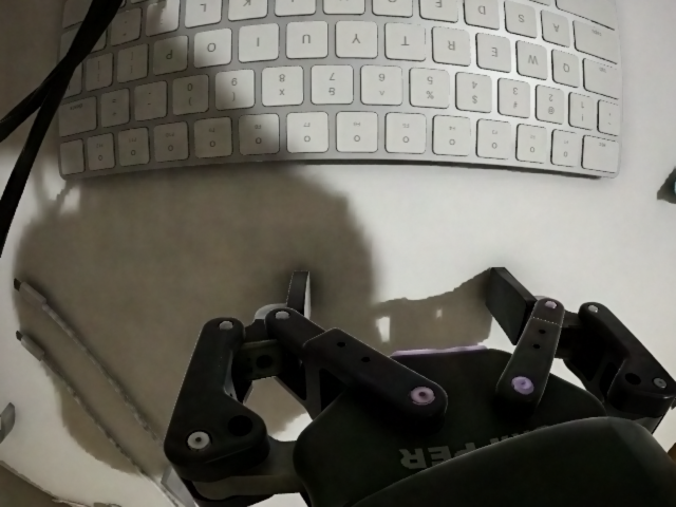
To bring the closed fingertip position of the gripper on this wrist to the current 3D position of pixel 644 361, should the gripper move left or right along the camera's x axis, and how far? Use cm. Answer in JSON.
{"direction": "right", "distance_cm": 6.6}

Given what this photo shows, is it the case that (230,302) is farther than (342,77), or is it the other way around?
(230,302)

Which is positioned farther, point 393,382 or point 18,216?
point 18,216

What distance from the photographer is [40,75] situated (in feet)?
0.382

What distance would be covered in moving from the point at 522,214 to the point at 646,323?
15.5 centimetres

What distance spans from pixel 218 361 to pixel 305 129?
88 mm

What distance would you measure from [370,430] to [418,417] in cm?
1.1

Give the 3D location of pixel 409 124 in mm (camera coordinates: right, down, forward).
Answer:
(27, -50, 125)

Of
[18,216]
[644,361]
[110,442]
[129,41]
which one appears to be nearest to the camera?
[644,361]

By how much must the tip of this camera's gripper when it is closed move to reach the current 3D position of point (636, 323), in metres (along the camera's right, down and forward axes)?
(0.178, 0.037, 0.003)

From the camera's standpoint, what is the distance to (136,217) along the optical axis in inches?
5.76

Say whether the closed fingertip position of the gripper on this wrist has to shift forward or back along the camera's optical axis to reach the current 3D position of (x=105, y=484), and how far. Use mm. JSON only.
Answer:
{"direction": "forward", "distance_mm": 70}

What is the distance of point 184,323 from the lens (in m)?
0.167

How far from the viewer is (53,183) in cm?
13.8

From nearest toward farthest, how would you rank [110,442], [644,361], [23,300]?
[644,361]
[23,300]
[110,442]

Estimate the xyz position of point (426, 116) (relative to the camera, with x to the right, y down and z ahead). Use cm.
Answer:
(3.4, -5.3, 12.5)

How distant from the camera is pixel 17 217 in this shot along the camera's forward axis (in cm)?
14.3

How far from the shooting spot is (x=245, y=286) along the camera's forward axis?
16.0cm

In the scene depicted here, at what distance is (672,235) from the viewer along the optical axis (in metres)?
0.152

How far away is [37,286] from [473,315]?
0.260 meters

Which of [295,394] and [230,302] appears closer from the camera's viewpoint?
[295,394]

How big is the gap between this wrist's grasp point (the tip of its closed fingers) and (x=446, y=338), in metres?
0.042

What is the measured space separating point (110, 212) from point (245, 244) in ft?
0.240

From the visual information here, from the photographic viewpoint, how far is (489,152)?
0.421ft

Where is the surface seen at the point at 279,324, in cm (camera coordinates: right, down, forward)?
(-1.9, 2.3, 10.7)

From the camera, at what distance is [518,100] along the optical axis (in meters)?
0.121

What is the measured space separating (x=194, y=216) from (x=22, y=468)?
489mm
